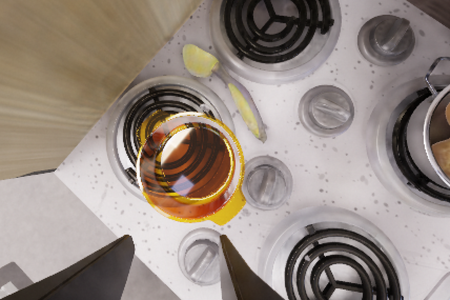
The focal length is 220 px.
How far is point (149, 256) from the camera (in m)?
0.23
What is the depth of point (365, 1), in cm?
23.2
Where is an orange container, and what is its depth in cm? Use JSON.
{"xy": [199, 156], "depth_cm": 20.9}
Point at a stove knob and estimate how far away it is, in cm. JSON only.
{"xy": [385, 44], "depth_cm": 21.0}
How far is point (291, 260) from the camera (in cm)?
19.7
